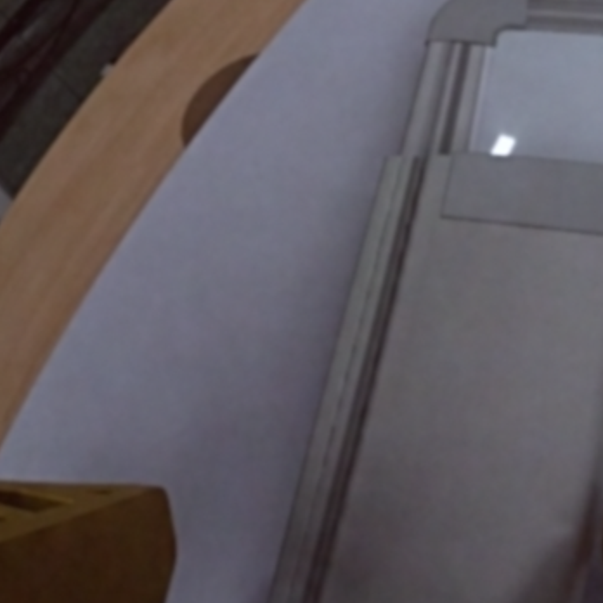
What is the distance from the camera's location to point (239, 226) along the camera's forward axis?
0.14 m

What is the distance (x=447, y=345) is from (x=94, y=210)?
0.500 feet

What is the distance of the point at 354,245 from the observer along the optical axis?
0.12 metres

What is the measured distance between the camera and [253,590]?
0.352 ft

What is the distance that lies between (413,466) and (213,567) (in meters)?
0.06

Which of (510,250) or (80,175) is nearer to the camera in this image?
(510,250)

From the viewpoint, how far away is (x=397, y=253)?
101mm

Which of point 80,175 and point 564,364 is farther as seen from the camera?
point 80,175

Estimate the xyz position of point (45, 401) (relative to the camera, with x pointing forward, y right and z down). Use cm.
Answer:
(14.5, -7.4, 3.0)

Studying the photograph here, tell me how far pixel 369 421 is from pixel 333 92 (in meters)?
0.09

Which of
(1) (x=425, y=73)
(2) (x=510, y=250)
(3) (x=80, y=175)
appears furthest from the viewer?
(3) (x=80, y=175)

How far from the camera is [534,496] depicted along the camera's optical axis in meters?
0.08

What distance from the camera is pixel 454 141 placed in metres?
0.11

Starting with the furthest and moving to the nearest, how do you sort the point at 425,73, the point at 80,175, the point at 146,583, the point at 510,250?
the point at 80,175 → the point at 425,73 → the point at 510,250 → the point at 146,583

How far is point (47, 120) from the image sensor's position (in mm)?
1253

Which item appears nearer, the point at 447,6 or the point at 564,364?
the point at 564,364

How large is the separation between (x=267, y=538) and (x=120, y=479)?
4.2 centimetres

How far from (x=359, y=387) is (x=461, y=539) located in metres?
0.03

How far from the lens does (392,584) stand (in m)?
0.08

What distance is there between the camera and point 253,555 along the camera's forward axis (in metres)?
0.11

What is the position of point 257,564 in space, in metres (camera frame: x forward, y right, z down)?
(0.109, -0.011, 0.057)

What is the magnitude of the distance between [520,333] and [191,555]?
87 mm

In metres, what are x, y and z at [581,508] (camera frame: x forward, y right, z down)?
(0.073, 0.042, 0.034)
